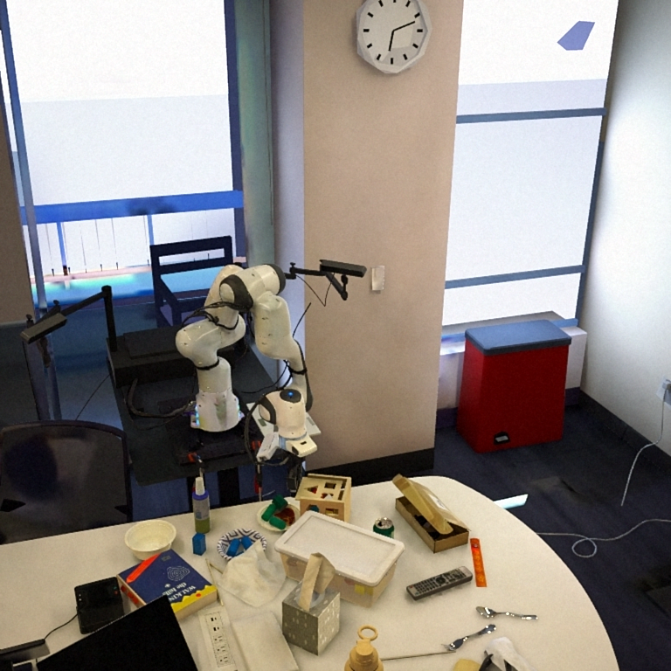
How far does the white bowl at pixel x=155, y=536 sit from the tissue box at pixel x=321, y=626? Tell me briefly.

About 0.71 m, straight-line.

Quick check: how far is the red bin at pixel x=503, y=387 from point x=463, y=563? Tell me briefly.

About 1.96 m, straight-line.

Tell me how far into the scene the tissue box at pixel x=321, y=626 sits, measured from the camera. Tell me briefly.

About 2.09 m from the camera.

Is it more than 1 m from the camera to the white bowl at pixel x=155, y=536?

Yes

I want to know how far the red bin at pixel x=503, y=387 is from the camera. Tell me briefly.

Close to 4.29 m.

